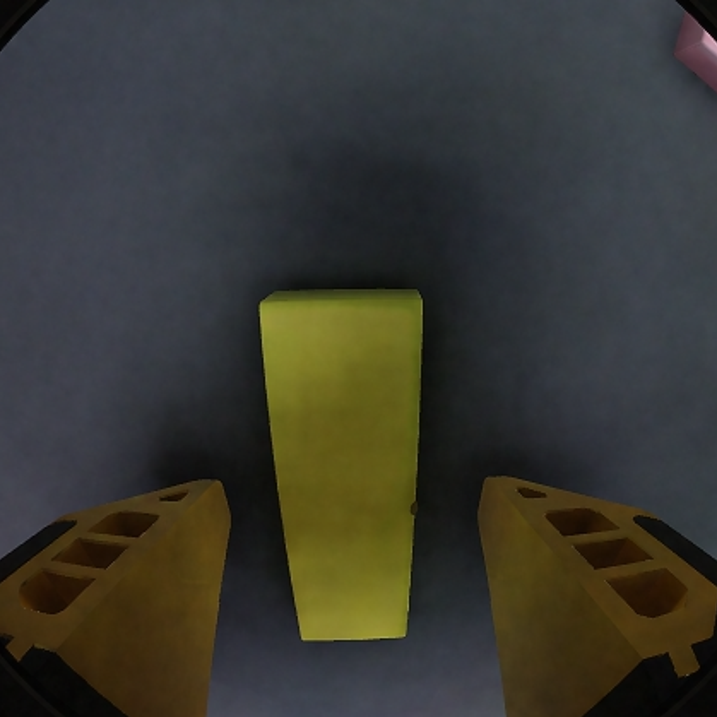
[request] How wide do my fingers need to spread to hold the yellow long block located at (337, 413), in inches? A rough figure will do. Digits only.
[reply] 1
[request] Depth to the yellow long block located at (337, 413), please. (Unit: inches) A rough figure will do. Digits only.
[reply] 3
